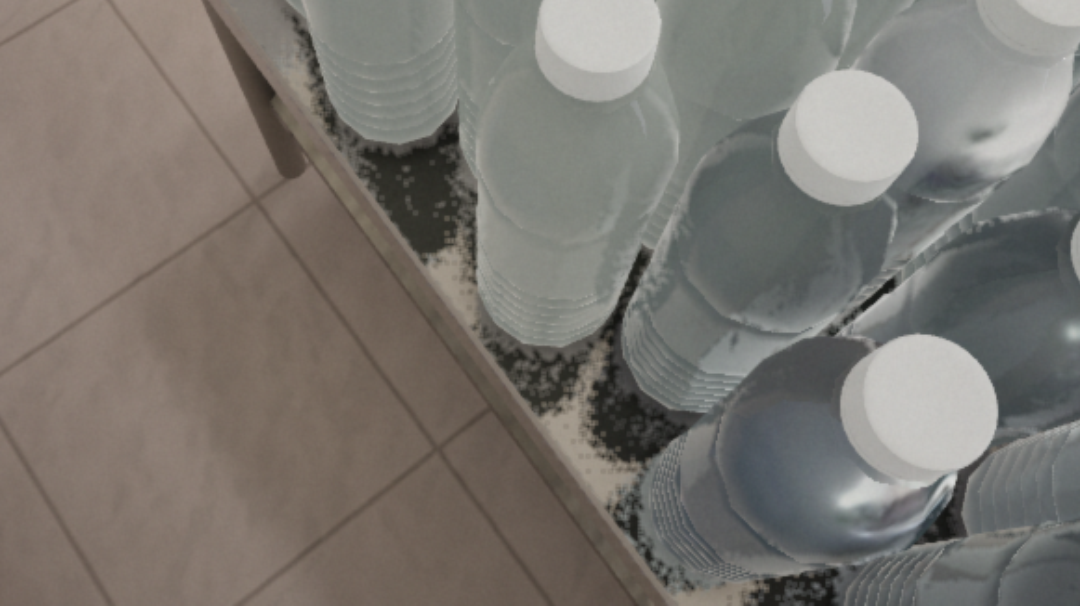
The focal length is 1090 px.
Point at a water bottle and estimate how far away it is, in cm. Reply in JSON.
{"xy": [880, 421], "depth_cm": 21.7}
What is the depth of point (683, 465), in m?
0.337
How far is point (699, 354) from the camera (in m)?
0.343
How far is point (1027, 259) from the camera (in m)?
0.263
